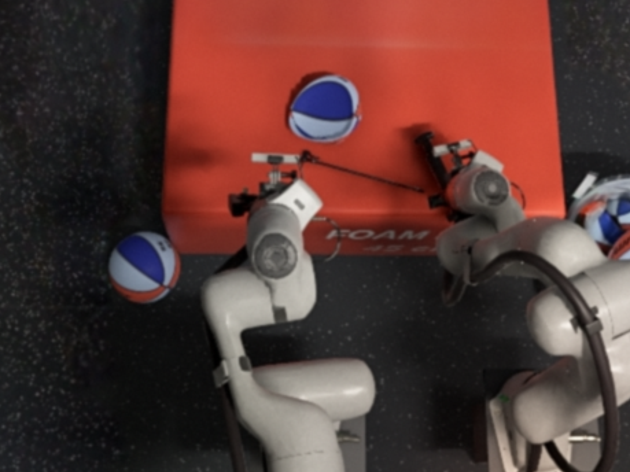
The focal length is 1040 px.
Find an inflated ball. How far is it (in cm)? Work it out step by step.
Pixel: (147, 260)
Edges: (120, 242), (168, 291)
Size in the image = √((168 − 120)² + (291 − 242)²) = 69 px
Actual size ≈ 17.0 cm
Depth = focal length × actual size / size in the image = 1040 × 17.0 / 69 = 256.2 cm
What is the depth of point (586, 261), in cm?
168.4
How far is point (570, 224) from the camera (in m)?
1.721
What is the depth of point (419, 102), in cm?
246.3
